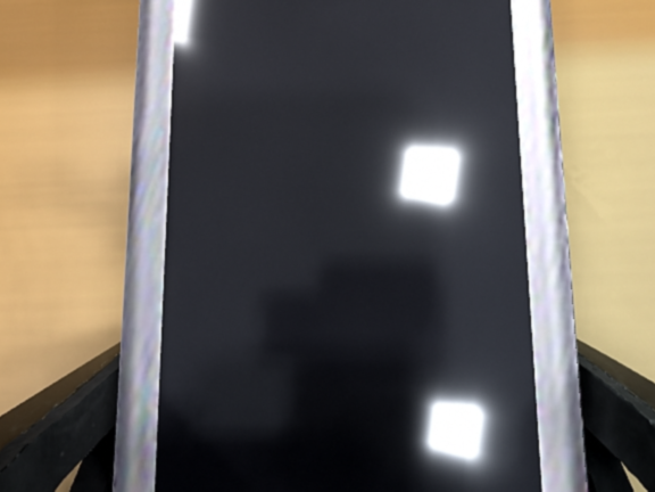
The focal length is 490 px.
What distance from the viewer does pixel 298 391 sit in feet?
0.261

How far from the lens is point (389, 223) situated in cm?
8.3

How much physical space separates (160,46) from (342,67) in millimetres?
34

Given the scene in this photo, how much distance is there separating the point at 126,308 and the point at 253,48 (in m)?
0.051

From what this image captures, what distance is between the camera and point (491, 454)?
7.7cm

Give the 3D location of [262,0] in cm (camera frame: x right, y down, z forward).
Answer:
(-1.2, -4.5, 9.0)

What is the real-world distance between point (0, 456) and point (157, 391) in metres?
0.026

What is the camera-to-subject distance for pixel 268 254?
8.3 cm

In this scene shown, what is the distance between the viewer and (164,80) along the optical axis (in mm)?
89

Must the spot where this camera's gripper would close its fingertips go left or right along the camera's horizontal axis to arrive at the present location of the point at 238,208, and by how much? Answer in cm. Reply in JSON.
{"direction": "left", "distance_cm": 1.9}

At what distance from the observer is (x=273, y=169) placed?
0.085m

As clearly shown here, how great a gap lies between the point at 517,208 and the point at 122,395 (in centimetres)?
7.4

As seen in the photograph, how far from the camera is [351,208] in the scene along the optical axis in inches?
3.29

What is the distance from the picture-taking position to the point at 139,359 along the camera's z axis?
82 mm

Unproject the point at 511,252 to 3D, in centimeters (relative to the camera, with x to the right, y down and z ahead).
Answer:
(3.1, 0.1, 8.1)

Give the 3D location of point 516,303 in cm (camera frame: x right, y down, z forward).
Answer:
(3.1, 0.9, 8.0)

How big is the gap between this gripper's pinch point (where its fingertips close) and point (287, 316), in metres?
0.023

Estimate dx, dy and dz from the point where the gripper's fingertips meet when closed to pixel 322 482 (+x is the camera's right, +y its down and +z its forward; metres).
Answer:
(-0.004, 0.015, -0.021)

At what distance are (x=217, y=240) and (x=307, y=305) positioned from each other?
1.9 centimetres

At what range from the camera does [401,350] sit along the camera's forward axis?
8.0cm
